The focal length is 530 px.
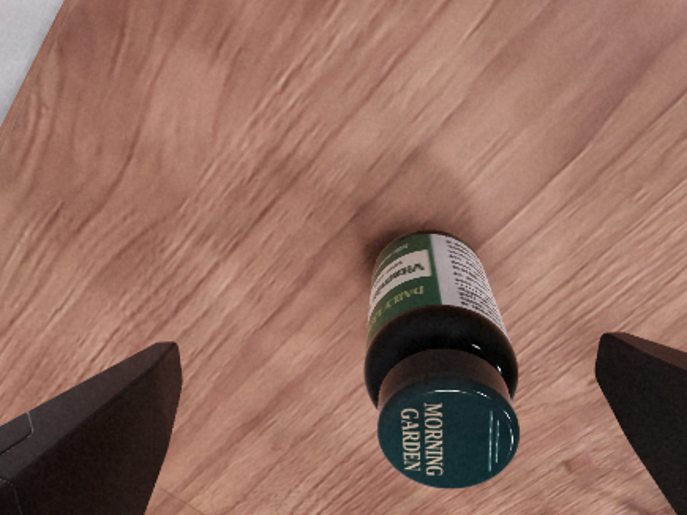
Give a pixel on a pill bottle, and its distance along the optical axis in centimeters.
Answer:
[428,400], 14.2 centimeters

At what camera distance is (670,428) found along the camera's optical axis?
0.298ft

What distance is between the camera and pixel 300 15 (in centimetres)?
20.7

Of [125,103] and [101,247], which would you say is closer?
[125,103]

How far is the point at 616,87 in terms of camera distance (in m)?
0.208

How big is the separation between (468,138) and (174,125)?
125 millimetres

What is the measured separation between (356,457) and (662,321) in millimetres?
164

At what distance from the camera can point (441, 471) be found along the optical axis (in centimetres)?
15.1

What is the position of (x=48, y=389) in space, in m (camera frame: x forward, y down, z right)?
(0.293, 0.076, -0.169)

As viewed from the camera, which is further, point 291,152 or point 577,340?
point 577,340

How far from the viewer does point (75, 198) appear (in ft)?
0.804

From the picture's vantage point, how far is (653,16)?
19.8 centimetres

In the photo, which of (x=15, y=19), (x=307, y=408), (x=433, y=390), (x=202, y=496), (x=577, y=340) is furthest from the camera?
(x=202, y=496)

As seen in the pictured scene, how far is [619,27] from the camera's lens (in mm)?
200

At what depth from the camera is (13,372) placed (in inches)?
11.42

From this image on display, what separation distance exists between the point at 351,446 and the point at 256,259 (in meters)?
0.118

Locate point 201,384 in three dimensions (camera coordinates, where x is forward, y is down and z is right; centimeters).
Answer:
(28.1, 6.9, -7.7)

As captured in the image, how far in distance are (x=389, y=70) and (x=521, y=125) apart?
57 millimetres
